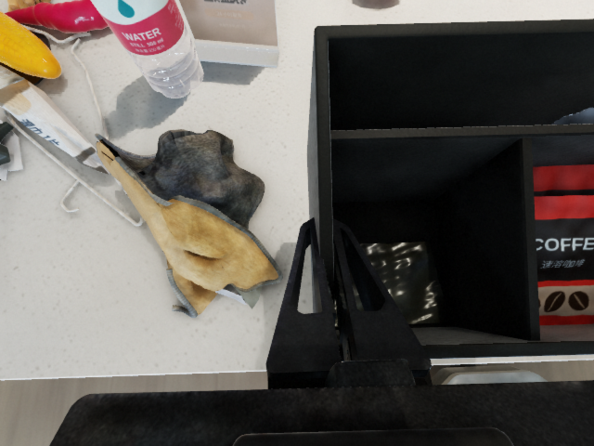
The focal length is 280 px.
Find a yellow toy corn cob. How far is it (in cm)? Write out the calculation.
Pixel: (19, 45)
Opposite edges: (13, 68), (35, 35)
Span in the image = √((35 - 13)² + (68 - 35)²) = 40 px
True span ≈ 4.3 cm
Depth = focal length · true span / span in the image = 280 · 4.3 / 40 = 30.1 cm
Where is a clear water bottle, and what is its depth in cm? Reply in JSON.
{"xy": [153, 32], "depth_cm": 23.7}
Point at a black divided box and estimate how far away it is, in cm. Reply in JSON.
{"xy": [457, 161], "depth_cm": 11.9}
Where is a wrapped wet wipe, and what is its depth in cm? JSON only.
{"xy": [39, 117], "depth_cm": 27.4}
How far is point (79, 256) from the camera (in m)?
0.270
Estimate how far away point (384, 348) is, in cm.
6.7
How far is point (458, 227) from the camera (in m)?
0.143
